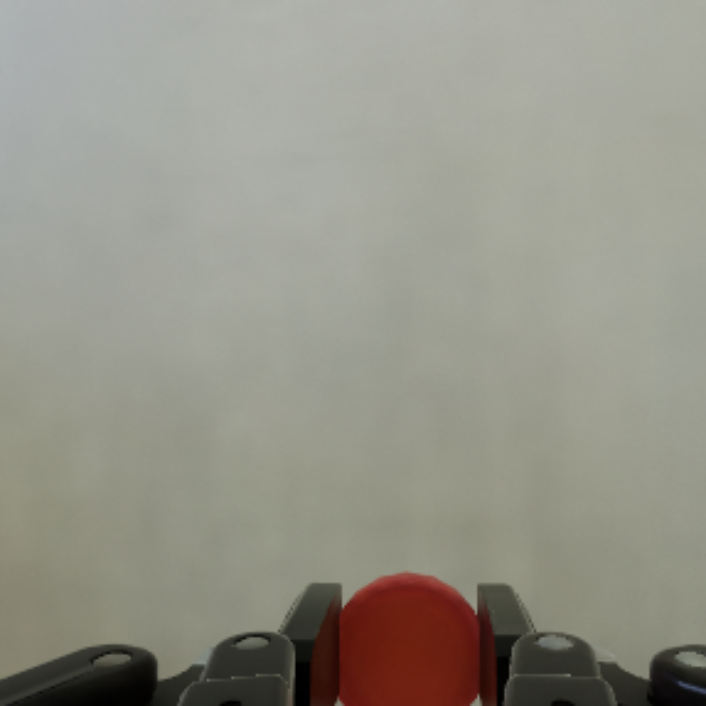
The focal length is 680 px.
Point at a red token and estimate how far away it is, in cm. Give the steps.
Location: (382, 648)
Endpoints: (339, 653), (479, 657)
Span in pixels = √((479 − 339)² + (657 − 653)²) = 140 px
Physical span ≈ 2.9 cm
Distance from the camera = focal length × physical span ÷ span in pixels = 680 × 2.9 ÷ 140 = 14.1 cm
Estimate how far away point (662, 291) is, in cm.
27.6
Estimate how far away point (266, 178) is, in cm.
30.2
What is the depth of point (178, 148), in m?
0.309
